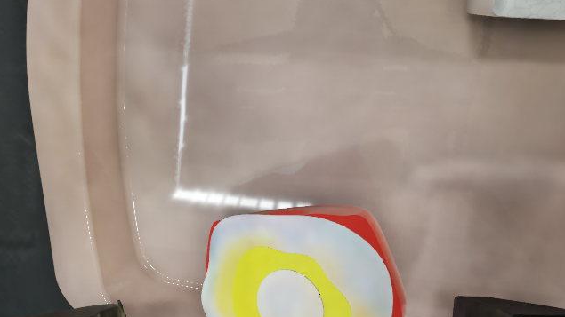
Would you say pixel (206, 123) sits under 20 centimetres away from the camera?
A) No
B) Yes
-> B) Yes
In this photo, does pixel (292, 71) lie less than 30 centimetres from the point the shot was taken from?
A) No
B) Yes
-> B) Yes
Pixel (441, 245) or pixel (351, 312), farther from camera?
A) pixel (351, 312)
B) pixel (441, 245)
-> B) pixel (441, 245)
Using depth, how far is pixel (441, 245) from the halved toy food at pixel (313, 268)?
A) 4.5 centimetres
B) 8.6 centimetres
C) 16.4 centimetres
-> A) 4.5 centimetres
